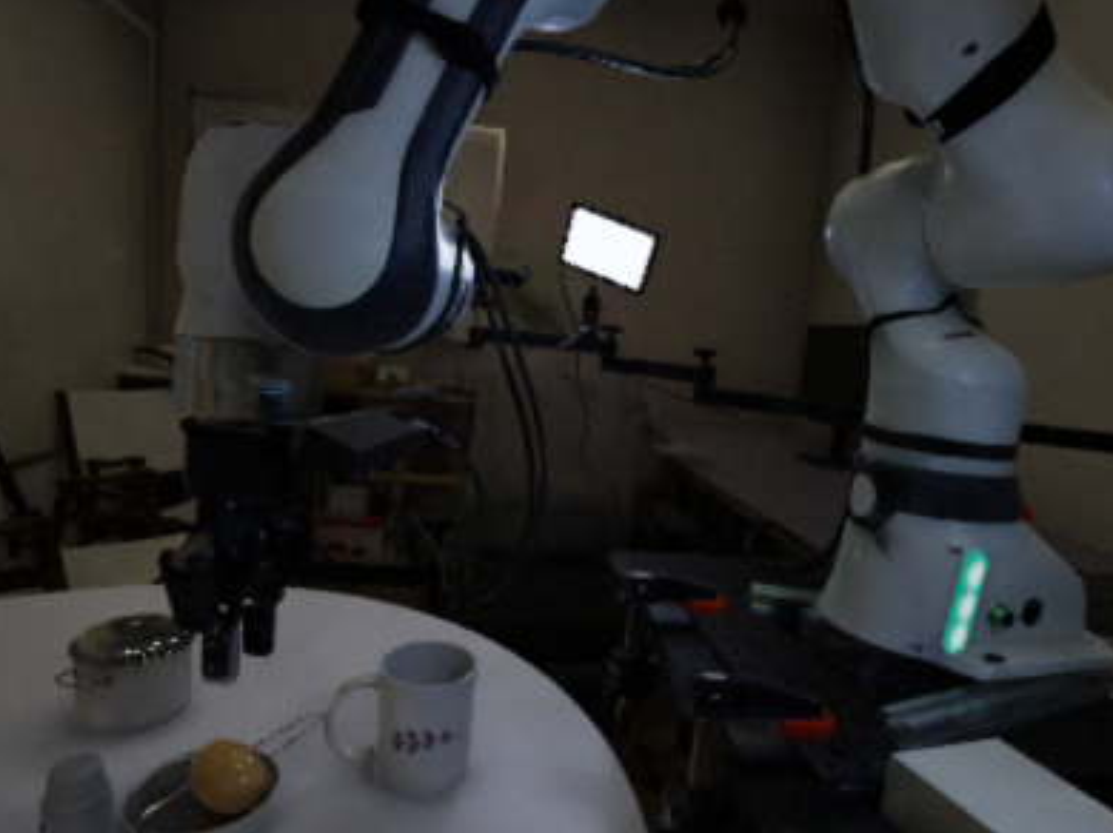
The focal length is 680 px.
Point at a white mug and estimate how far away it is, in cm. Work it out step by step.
Location: (403, 760)
Opposite edges: (326, 718), (473, 718)
Size in pixels = 473 - 326 = 147 px
Real size: about 11.9 cm
Distance = focal length * real size / size in pixels = 680 * 11.9 / 147 = 55.0 cm
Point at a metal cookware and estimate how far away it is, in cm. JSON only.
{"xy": [152, 631], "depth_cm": 61.2}
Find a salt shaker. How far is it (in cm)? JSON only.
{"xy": [84, 803], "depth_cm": 43.6}
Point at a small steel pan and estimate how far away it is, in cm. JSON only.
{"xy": [155, 797], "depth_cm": 51.4}
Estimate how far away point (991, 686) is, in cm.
50.8
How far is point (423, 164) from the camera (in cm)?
32.1
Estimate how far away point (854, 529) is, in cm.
55.8
